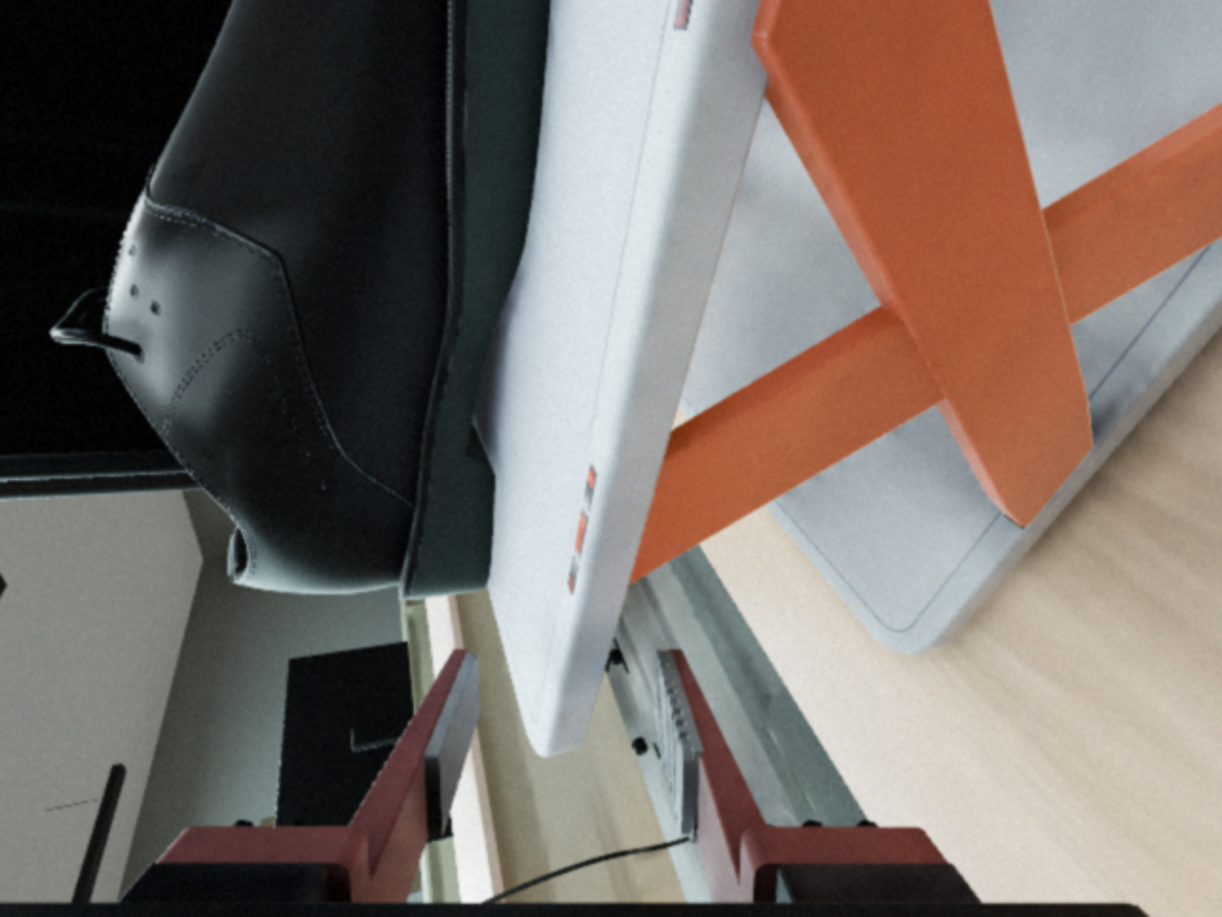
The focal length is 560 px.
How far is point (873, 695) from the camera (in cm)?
25.9
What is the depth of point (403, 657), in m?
1.68
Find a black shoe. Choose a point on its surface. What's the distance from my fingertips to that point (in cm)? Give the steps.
Where the fingertips would meet: at (567, 684), depth ~ 15.1 cm
Black shoe: at (393, 92), depth ~ 11.9 cm
Forward = object depth - fingertip depth = 11.9 - 15.1 = -3.2 cm
Right of the fingertips ~ -3.6 cm
Down from the fingertips ~ -13.9 cm
Distance = sqrt(forward**2 + right**2 + down**2) = sqrt((-3.2)**2 + (-3.6)**2 + (-13.9)**2) = 14.7 cm
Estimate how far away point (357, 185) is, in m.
0.13
